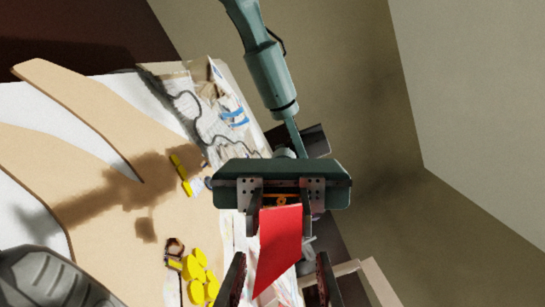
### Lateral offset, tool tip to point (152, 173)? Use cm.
left: 17.3

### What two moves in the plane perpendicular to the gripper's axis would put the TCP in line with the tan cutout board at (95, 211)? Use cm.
left: 16.8 and up: 2.1

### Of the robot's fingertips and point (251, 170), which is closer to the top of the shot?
point (251, 170)

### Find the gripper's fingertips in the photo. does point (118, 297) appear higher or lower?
lower

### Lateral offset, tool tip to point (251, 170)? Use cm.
left: 3.6

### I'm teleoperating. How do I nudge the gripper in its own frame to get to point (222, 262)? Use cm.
left: 10.1, down: 12.8 and forward: 18.4

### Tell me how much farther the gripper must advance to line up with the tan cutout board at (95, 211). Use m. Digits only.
0.044

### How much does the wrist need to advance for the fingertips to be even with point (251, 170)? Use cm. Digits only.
10.0

